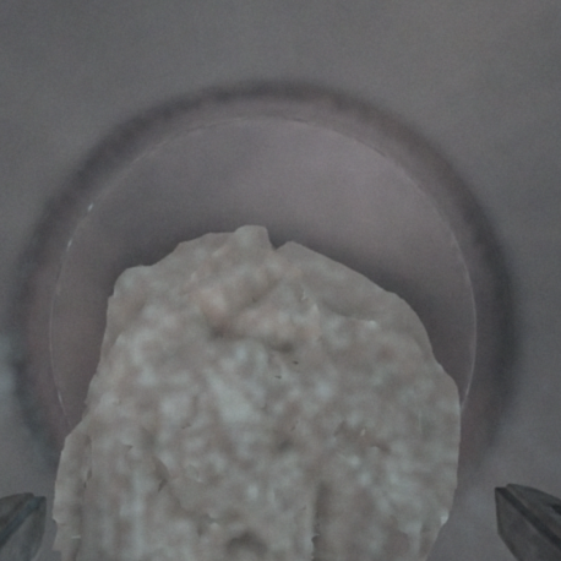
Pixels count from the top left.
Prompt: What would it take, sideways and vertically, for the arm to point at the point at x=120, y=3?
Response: left by 3.6 centimeters; up by 11.0 centimeters

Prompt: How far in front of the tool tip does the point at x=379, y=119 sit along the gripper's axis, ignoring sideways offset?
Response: about 7.4 centimeters

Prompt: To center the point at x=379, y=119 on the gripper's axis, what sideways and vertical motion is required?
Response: right by 4.4 centimeters; up by 10.1 centimeters

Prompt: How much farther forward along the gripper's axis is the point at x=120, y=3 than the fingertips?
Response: about 1.5 centimeters

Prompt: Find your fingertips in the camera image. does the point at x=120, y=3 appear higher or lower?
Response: higher

